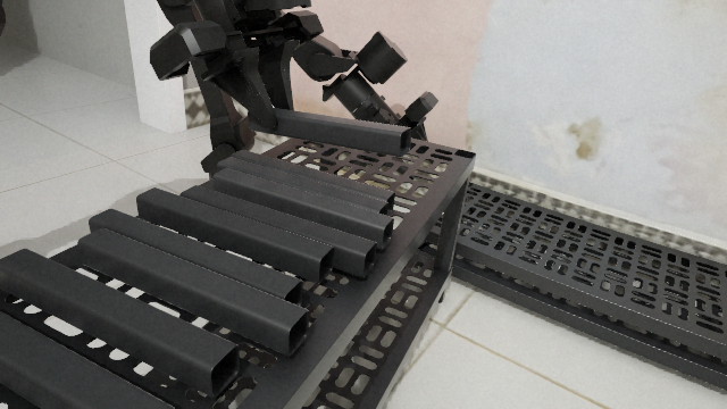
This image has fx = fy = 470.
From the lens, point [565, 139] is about 80.3 centimeters away.
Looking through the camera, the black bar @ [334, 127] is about 42.8 centimeters away.
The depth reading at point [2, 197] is 85.3 centimeters.
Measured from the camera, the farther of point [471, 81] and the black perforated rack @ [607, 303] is point [471, 81].
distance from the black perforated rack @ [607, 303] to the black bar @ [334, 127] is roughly 43.8 centimeters
